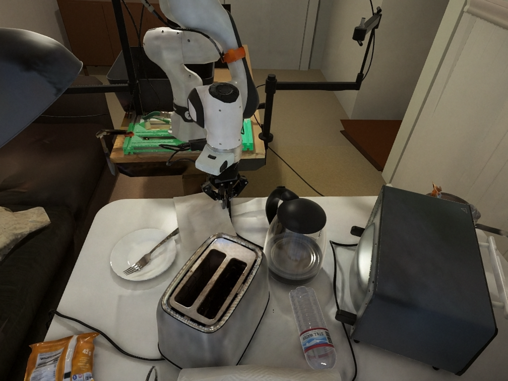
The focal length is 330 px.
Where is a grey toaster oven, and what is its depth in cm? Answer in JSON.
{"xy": [440, 264], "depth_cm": 65.9}
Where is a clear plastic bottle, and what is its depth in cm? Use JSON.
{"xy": [307, 308], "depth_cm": 72.8}
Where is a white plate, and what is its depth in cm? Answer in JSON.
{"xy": [162, 259], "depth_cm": 87.7}
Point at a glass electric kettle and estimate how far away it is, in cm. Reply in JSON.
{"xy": [301, 260], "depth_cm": 75.0}
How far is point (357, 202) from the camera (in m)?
1.094
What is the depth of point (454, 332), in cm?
59.1
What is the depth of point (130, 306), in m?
0.774
